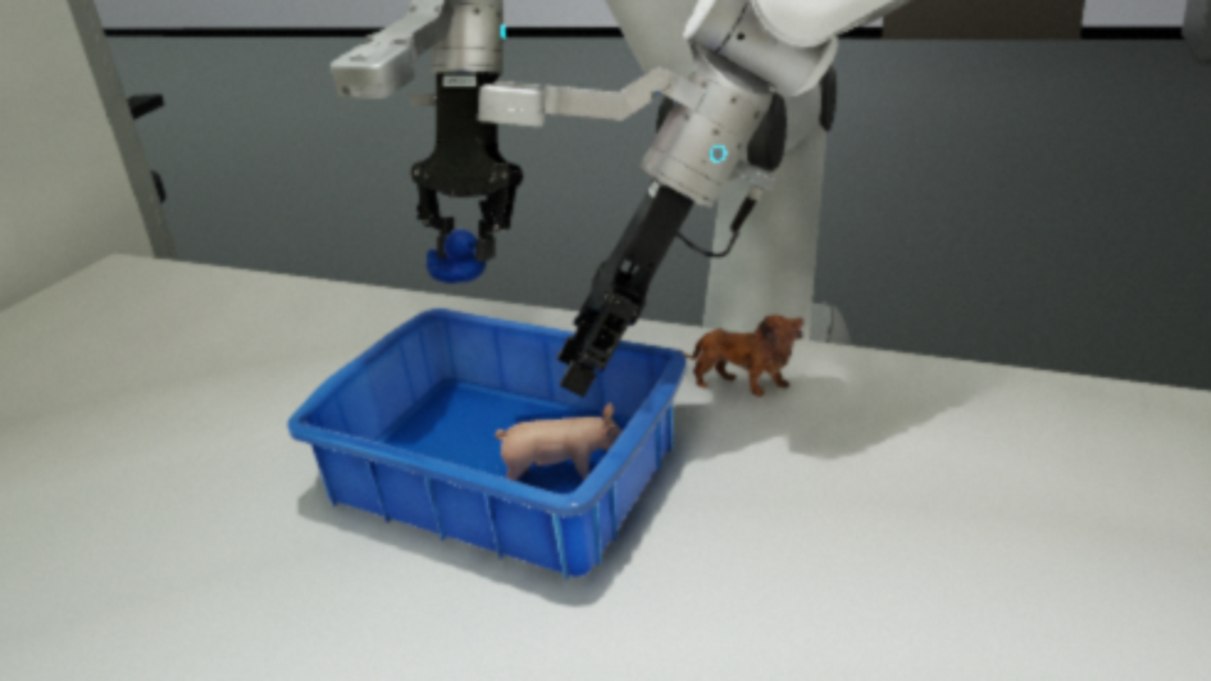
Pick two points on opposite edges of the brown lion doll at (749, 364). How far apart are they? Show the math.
Real size ≈ 5.5 cm
Edges: (741, 333), (757, 396)
Size in pixels = √((757 - 741)² + (396 - 333)²) = 65 px
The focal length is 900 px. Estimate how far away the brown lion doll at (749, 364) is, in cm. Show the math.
Depth = focal length · real size / size in pixels = 900 · 5.5 / 65 = 76.2 cm
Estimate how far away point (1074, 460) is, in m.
0.633
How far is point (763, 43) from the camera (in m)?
0.574
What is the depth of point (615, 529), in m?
0.596
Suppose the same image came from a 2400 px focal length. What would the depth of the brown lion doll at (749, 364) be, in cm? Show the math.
Depth = focal length · real size / size in pixels = 2400 · 5.5 / 65 = 203.1 cm
